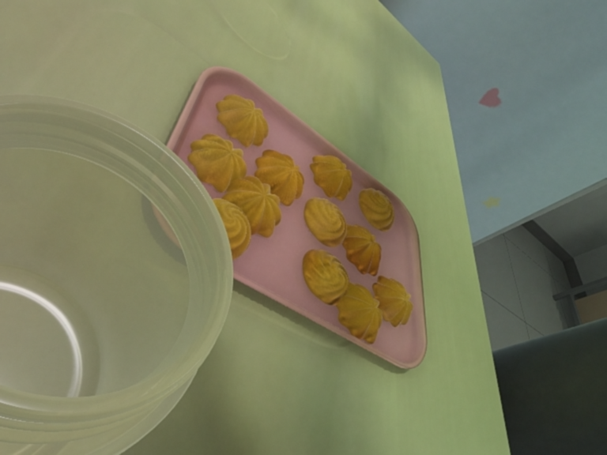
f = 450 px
Relative to the camera, the spot at (x=205, y=72) is deeper than the spot at (x=234, y=225) by 2.3 inches.
In camera coordinates, the spot at (x=401, y=365) has a depth of 12.6 inches.
Measured from the camera, the farther of the swirl cookie at (x=324, y=228) and the star cookie at (x=224, y=160) is the swirl cookie.
When the spot at (x=262, y=105) and the spot at (x=526, y=411) are compared by distance to the camera, the closer is the spot at (x=262, y=105).
The range from the camera to the spot at (x=555, y=351) is 17.3 inches.
